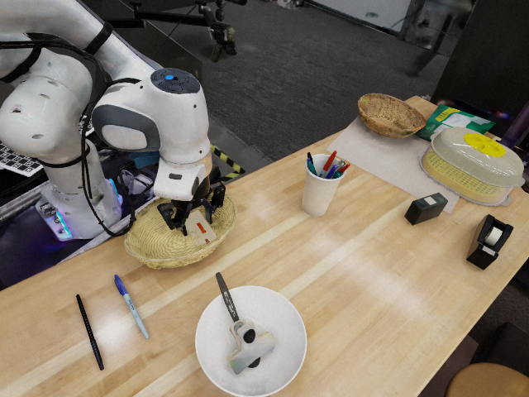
[request] How broad is the black tape dispenser seen at (498, 231)? Answer in cm.
[reply] roughly 6.9 cm
[request] Give me the depth of the container lid seen at (470, 156). Answer in cm.
[reply] It's roughly 88.6 cm from the lens.
